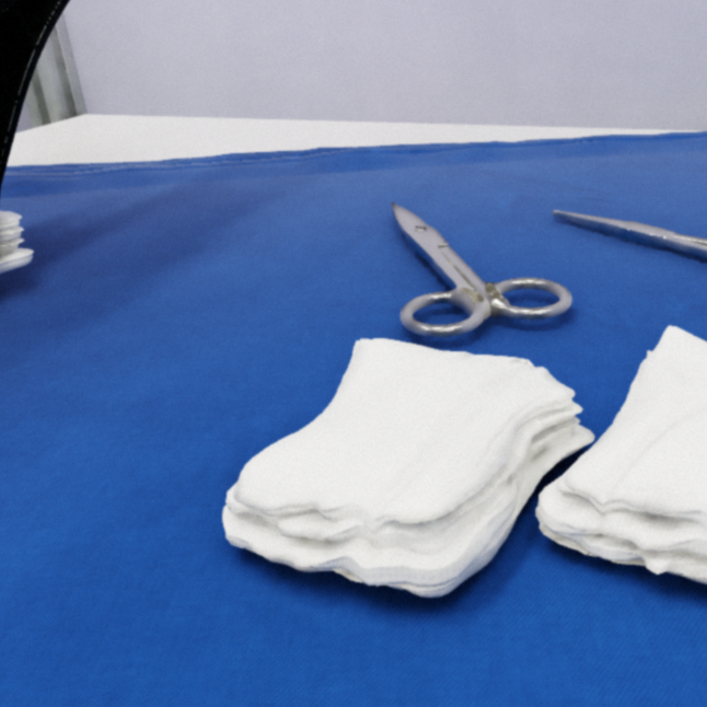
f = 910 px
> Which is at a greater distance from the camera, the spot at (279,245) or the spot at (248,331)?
the spot at (279,245)
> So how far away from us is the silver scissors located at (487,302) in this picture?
~0.277 m
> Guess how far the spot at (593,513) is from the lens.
~0.167 m
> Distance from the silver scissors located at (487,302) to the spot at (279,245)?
~0.123 m
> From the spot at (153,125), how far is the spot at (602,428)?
~0.514 m
